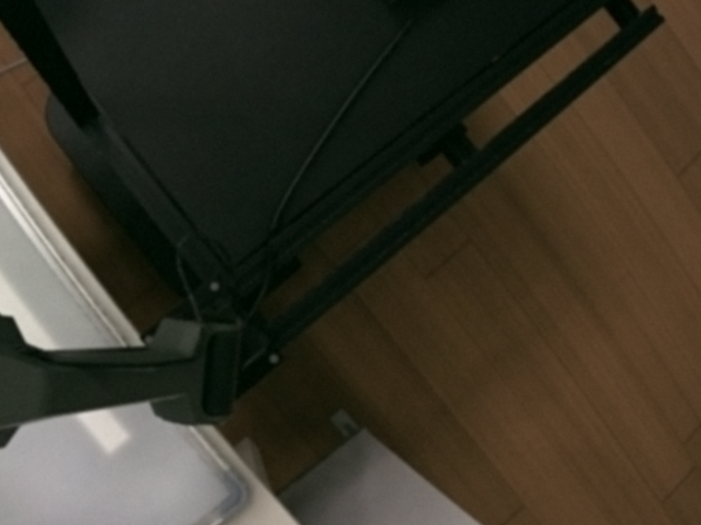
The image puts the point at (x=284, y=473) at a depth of 1.56 metres.
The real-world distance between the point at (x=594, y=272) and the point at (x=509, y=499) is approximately 0.61 metres.
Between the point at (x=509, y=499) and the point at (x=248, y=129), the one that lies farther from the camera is the point at (x=509, y=499).
